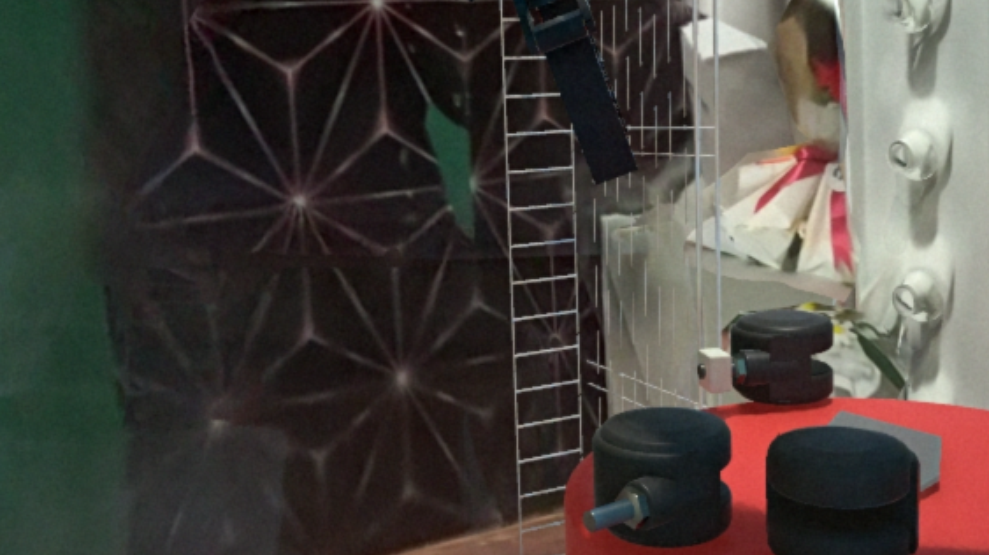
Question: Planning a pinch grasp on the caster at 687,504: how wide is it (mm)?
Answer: 47

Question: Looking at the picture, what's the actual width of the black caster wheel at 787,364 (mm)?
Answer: 57

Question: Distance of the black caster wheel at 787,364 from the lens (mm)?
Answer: 607

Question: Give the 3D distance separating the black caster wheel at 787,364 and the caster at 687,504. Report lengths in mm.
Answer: 190

